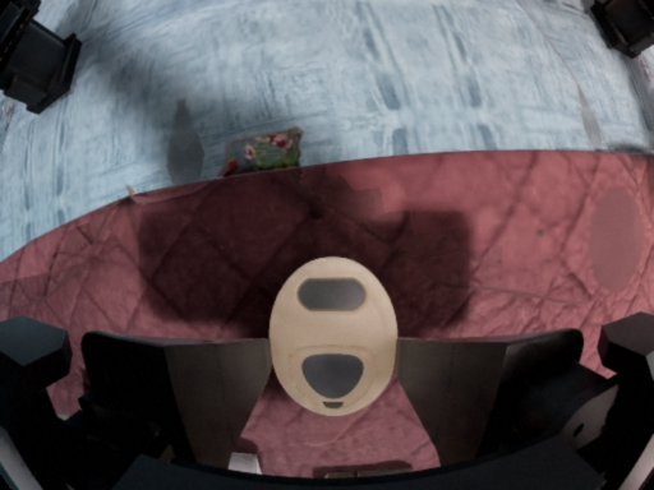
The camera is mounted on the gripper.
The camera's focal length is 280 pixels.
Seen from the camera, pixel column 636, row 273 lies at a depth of 13 cm.
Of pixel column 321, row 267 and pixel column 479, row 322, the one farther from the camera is pixel column 479, row 322.
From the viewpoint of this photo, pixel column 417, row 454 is 15 cm away.
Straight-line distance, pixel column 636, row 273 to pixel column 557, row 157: 14 cm.
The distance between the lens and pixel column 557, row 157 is 13 cm.
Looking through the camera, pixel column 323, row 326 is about 10 cm away.
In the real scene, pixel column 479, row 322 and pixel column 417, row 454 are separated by 11 cm, point to point.
